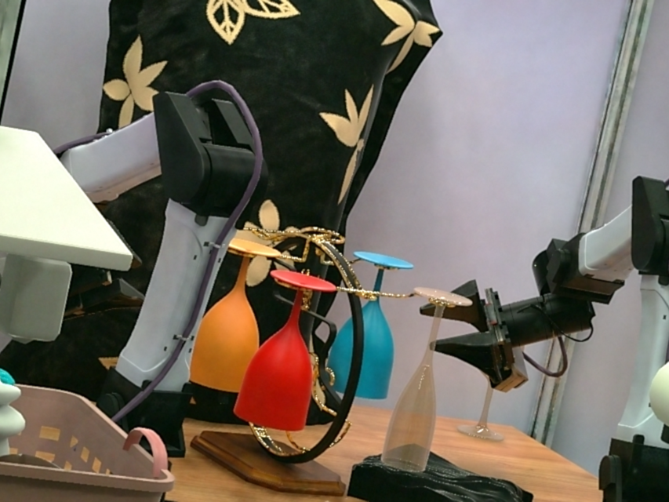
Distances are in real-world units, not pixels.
The distance of point [496, 124] from point [272, 230] is about 62 centimeters.
Taking depth into account, the wine glass rack at [286, 468] and the red wine glass at [270, 387] are 21 centimeters apart.
By my estimate, the wine glass rack at [286, 468] is 277 centimeters from the camera.
Of point [106, 145] and point [627, 61], the one farther from the camera is point [627, 61].
The red wine glass at [270, 387] is at a depth of 259 centimeters.
